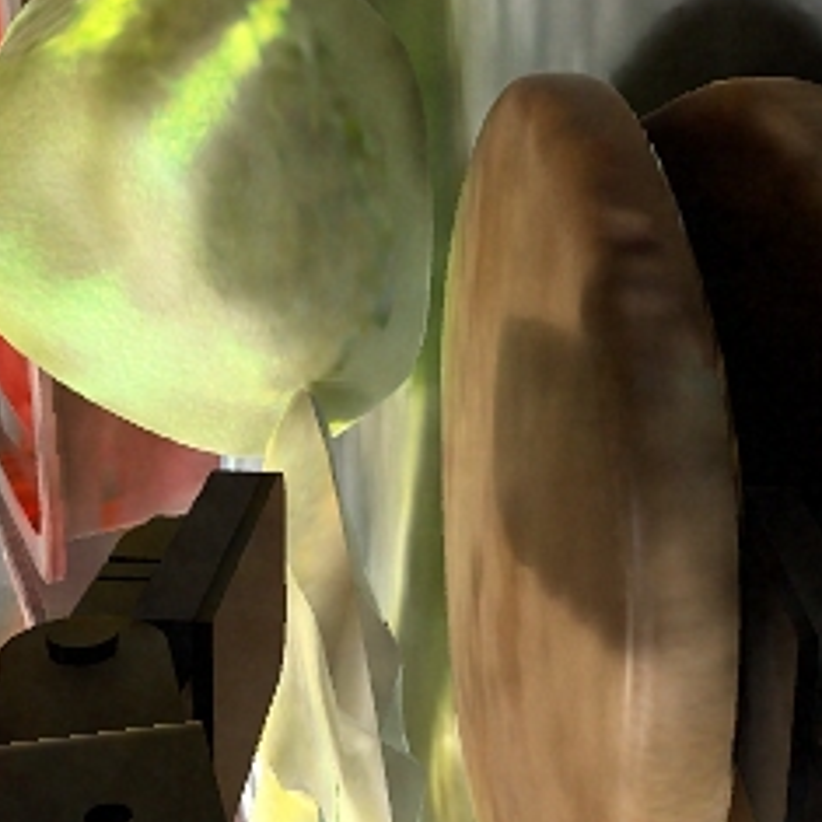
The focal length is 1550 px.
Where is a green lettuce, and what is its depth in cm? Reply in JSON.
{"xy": [260, 141], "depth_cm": 24.0}
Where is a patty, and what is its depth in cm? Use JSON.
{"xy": [585, 529], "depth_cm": 14.0}
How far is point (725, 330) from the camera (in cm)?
16.4
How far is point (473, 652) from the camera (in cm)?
18.9
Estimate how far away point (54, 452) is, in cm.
37.8
